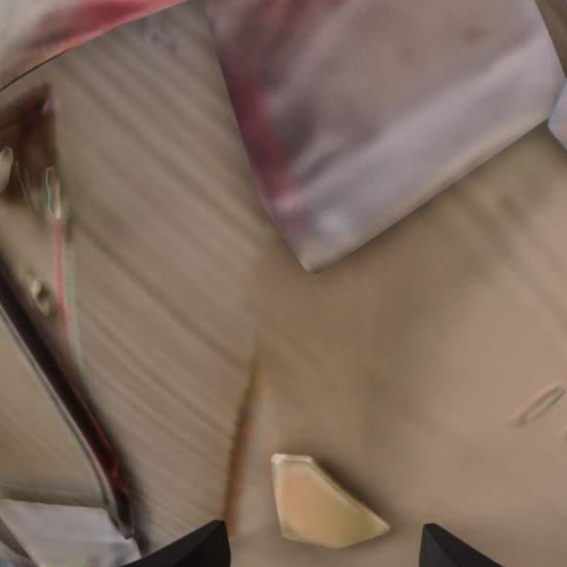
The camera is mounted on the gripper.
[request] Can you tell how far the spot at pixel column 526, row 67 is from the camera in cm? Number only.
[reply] 5.2
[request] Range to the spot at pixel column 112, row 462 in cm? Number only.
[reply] 9.5
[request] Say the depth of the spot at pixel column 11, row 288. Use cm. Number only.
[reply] 8.2
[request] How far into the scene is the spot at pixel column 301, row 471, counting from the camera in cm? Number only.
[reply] 8.4
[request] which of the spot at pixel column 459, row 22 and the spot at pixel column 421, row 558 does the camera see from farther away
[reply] spot at pixel column 421, row 558
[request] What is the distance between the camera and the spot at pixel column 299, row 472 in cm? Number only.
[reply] 8.4
